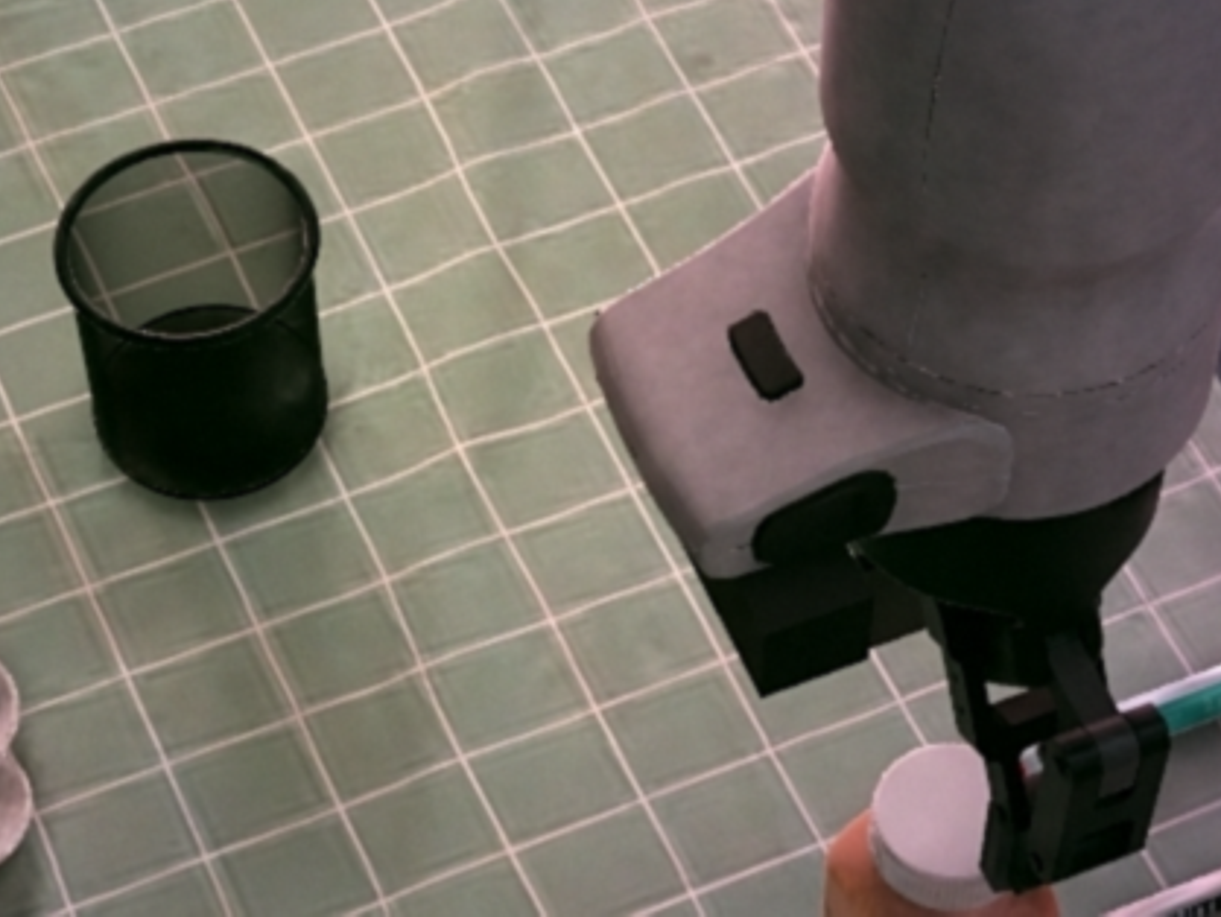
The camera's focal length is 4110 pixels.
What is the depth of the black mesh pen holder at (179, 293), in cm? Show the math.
Actual span ≈ 12.8 cm
Edges: (160, 140), (248, 493)
Apparent span = √((248 − 160)² + (493 − 140)²) = 364 px
Distance from the camera = focal length × actual span / apparent span = 4110 × 12.8 / 364 = 144.5 cm
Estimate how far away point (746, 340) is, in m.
0.85
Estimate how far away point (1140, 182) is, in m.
0.77
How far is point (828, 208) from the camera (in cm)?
83.6
